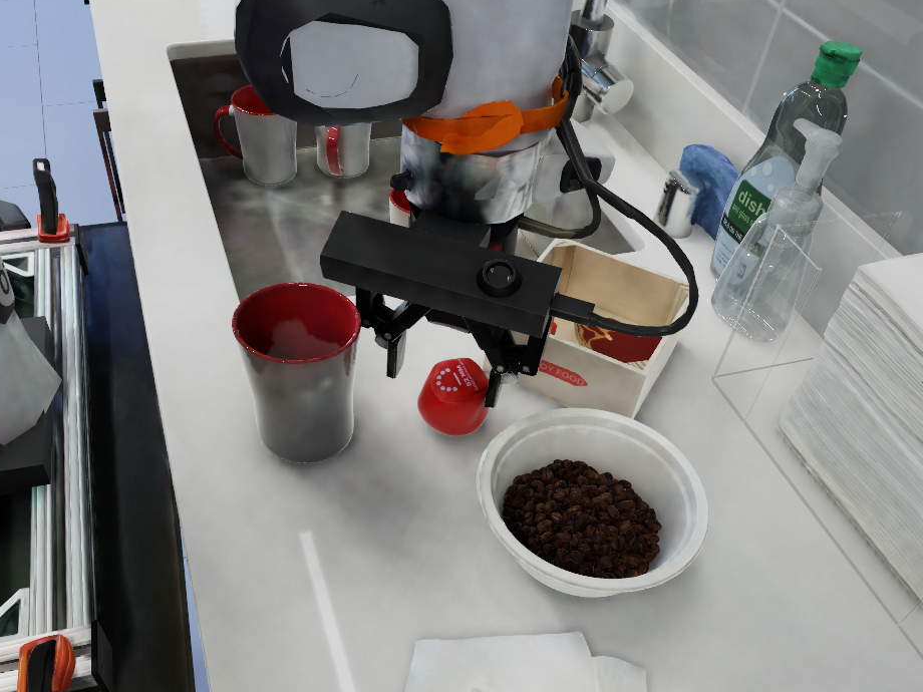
Quick one: is the white bowl near (620, 442) under 0.07 metres wide? No.
The white bowl near (620, 442) — depth? Roughly is fine. Use a full sentence. The white bowl near (620, 442) is at a depth of 0.63 metres.
Any idea how far the coffee beans near (575, 496) is from the white bowl near (620, 442)? Roughly is fine. Use a full sentence. The actual distance between the coffee beans near (575, 496) and the white bowl near (620, 442) is close to 0.06 metres.
